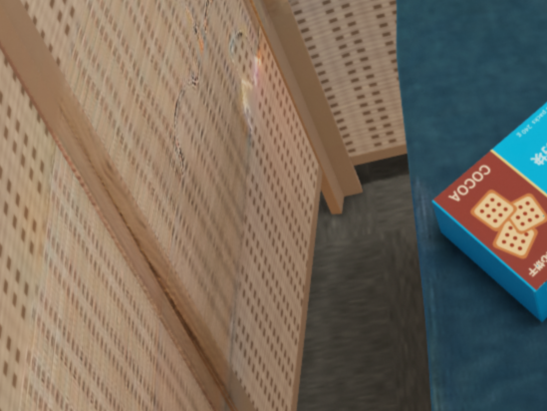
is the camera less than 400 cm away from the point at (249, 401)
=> yep
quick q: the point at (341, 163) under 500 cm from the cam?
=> yep
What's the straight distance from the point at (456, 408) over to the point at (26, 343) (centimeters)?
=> 36 cm
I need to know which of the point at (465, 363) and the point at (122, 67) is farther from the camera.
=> the point at (122, 67)
